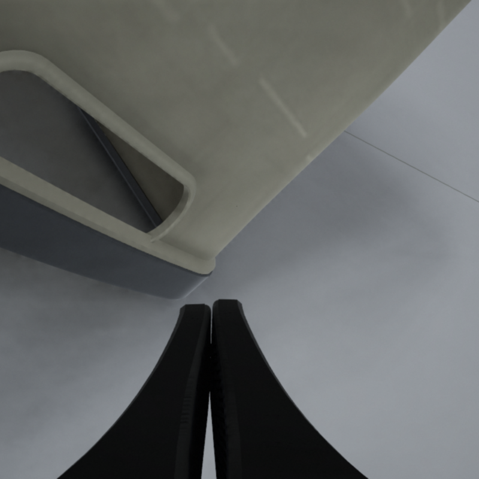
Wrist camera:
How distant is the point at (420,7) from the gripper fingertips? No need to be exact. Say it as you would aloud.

Thirteen centimetres.

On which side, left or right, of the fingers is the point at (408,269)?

Right.

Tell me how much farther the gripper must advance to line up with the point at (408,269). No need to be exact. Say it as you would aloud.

Seventeen centimetres.

